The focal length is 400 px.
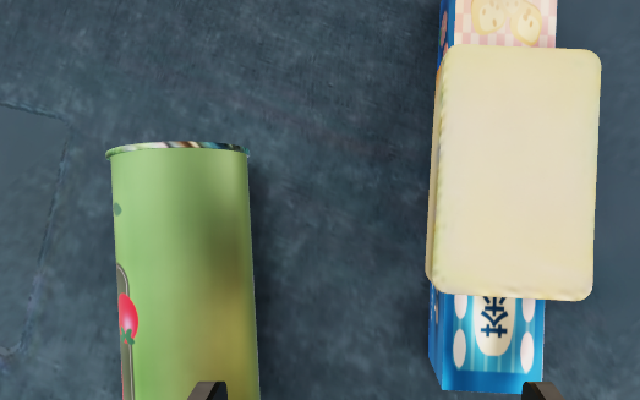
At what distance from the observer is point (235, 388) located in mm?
204

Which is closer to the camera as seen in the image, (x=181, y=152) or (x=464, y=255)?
(x=464, y=255)

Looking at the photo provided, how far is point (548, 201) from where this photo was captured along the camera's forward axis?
0.550 feet

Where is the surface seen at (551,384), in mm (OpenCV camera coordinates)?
(64, 51, 104)

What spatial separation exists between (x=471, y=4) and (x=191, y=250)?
0.185 m

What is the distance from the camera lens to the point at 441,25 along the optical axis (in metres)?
0.240

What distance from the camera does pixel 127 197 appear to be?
19.9cm

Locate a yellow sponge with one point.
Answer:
(539,200)

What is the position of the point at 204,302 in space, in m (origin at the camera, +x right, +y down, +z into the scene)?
(-0.054, 0.049, 0.197)

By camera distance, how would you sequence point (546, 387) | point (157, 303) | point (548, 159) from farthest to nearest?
point (157, 303) > point (548, 159) > point (546, 387)

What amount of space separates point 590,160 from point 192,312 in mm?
193

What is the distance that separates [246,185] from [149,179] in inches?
1.93

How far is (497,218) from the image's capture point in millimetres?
170

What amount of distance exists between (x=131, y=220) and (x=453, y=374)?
0.175 metres

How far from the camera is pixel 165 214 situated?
0.637 ft

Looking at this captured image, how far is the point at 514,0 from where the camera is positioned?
0.197m

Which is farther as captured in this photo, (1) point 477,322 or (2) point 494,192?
(1) point 477,322

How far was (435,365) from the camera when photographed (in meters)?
0.221
